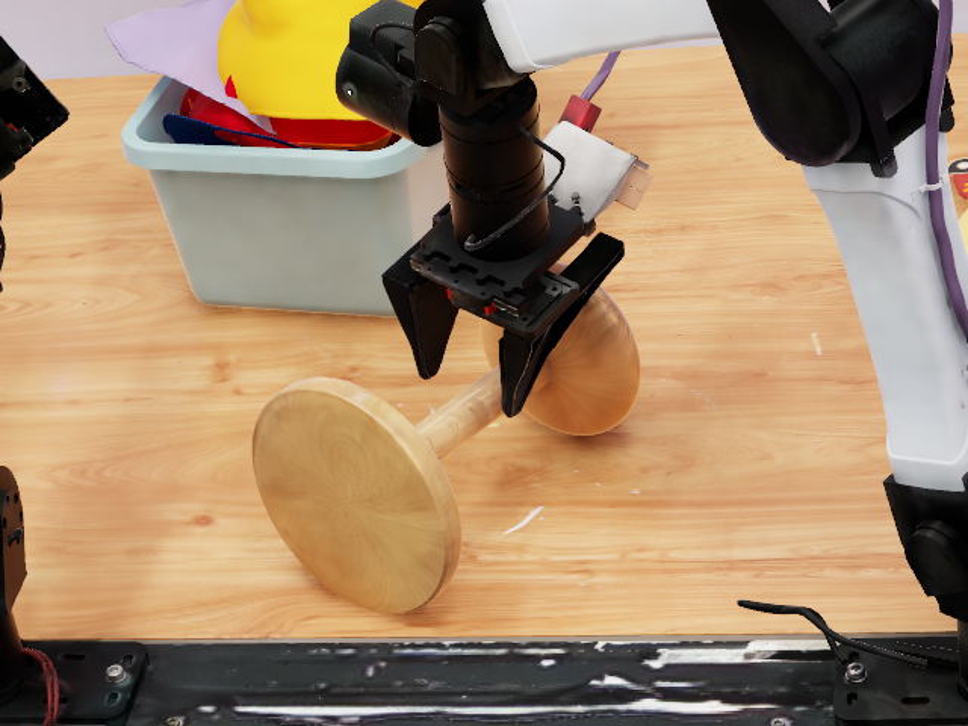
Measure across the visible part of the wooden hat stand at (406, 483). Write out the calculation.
Physical size ≈ 12.3 cm
Edge pixels: (375, 393), (443, 589)
Size in pixels = √((443 - 375)² + (589 - 393)²) = 207 px
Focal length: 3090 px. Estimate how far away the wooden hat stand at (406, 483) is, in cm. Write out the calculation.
Depth = focal length × physical size / size in pixels = 3090 × 12.3 / 207 = 183.6 cm
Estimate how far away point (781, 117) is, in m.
1.551
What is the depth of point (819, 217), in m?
2.147
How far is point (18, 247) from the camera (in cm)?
227.8
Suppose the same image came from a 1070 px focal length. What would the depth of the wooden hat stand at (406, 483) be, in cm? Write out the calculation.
Depth = focal length × physical size / size in pixels = 1070 × 12.3 / 207 = 63.6 cm
